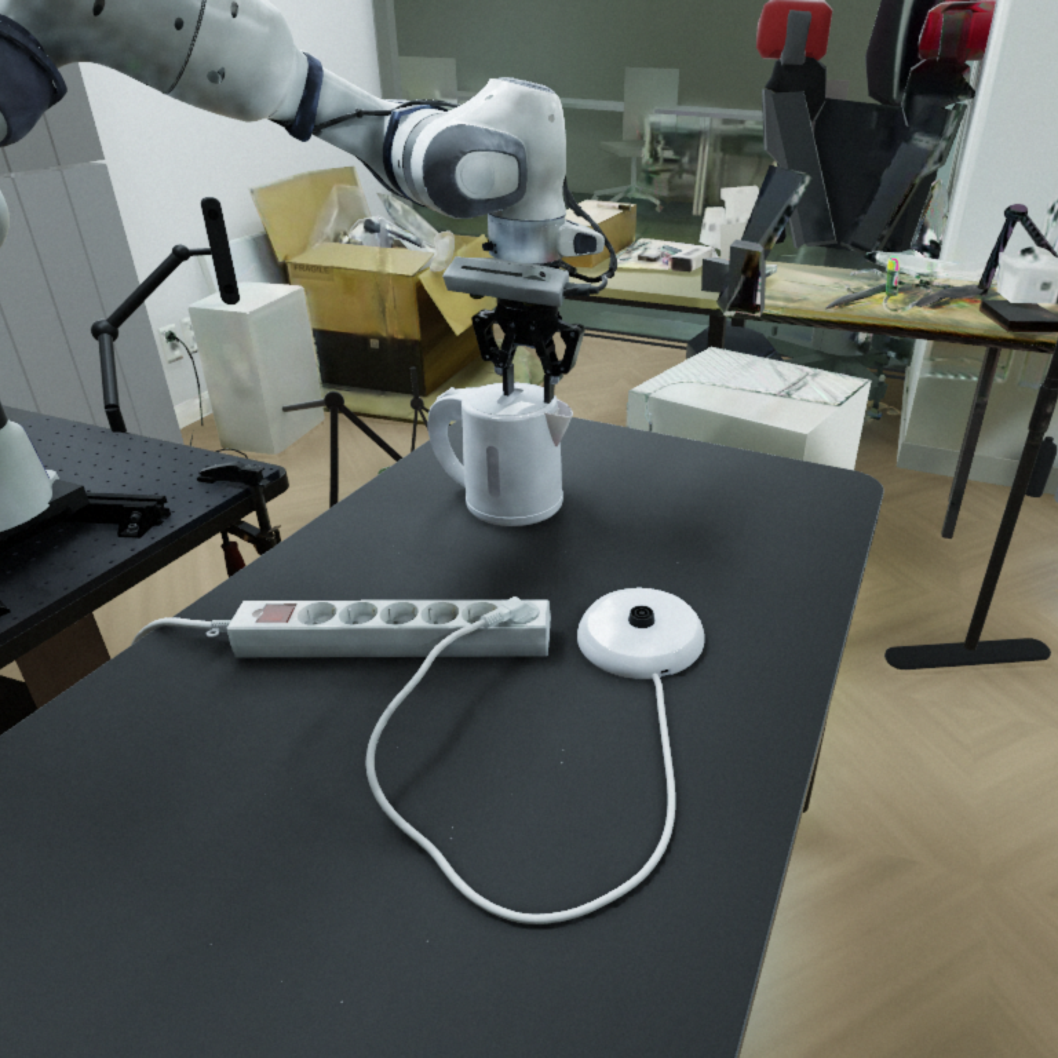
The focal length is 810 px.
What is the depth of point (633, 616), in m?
0.87
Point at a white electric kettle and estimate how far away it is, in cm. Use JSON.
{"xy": [518, 430], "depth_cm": 101.5}
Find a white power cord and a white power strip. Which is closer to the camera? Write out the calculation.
White power cord: at (431, 656), depth ≈ 75.0 cm
White power strip: at (323, 624), depth ≈ 82.9 cm
Depths: 75.0 < 82.9
Closer to the camera: white power cord
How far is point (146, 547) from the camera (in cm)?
100.8
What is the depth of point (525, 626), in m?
0.84
